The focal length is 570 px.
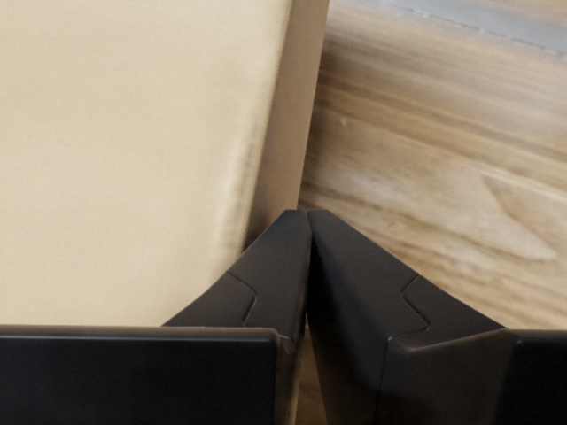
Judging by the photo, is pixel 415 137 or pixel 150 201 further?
pixel 415 137

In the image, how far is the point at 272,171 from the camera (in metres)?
0.110

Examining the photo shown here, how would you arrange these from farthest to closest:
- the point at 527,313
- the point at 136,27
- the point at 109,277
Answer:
1. the point at 527,313
2. the point at 136,27
3. the point at 109,277

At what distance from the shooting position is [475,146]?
0.733ft

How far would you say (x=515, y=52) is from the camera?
9.61 inches

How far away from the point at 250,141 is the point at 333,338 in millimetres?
37

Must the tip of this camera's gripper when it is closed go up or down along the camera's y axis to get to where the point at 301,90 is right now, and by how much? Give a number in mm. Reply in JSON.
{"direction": "up", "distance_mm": 35}

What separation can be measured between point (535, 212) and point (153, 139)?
0.519 ft

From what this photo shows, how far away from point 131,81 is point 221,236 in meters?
0.039

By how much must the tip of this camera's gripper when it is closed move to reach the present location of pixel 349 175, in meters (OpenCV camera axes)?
(0.022, -0.019, 0.110)

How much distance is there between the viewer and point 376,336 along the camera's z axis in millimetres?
63

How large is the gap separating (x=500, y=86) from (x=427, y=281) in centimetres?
18.7

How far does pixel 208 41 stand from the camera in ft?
0.364

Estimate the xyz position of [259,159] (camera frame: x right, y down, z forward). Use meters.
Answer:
(-0.004, -0.009, 0.098)

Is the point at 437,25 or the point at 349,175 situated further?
the point at 437,25

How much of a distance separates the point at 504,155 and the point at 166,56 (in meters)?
0.155

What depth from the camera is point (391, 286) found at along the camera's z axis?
7.3 cm

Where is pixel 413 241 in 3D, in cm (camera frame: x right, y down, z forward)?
(4.7, 1.0, 20.6)

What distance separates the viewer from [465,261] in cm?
20.1

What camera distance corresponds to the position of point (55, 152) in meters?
0.101

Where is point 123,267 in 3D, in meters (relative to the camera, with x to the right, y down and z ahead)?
(-0.025, 0.009, 0.089)

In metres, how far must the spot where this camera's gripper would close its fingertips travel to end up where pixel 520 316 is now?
0.114

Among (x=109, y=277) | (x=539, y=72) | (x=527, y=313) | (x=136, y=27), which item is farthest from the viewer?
(x=539, y=72)

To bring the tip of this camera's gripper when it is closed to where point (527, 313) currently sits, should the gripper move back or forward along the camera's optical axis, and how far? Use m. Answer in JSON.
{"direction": "forward", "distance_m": 0.080}

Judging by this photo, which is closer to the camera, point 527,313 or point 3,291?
point 3,291

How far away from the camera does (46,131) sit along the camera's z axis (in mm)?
104

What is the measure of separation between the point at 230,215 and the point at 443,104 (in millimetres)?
167
